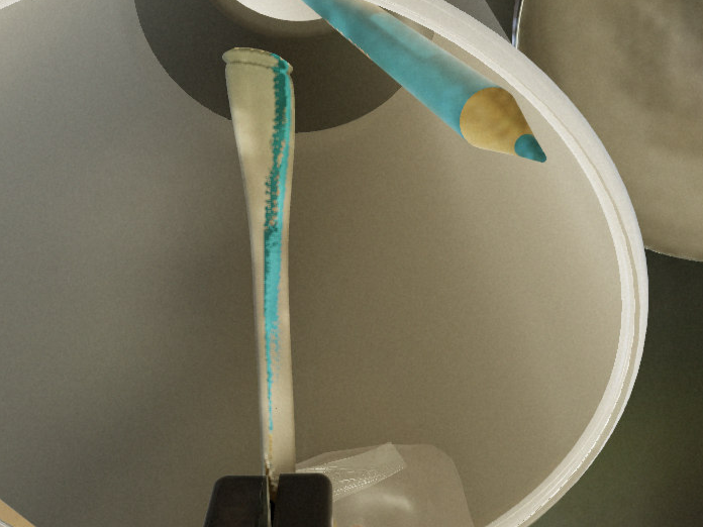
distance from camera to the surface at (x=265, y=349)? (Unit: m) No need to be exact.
Estimated at 0.15 metres.
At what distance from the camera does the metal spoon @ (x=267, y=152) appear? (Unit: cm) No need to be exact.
I'd say 17 centimetres.
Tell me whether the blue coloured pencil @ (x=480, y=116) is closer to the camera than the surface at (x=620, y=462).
Yes.
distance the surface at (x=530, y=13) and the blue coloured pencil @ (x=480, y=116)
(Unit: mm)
Around 136 millimetres, point to point.
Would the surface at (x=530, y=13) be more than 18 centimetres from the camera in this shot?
Yes.
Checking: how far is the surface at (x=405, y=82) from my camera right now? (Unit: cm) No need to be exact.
That's 13 centimetres.
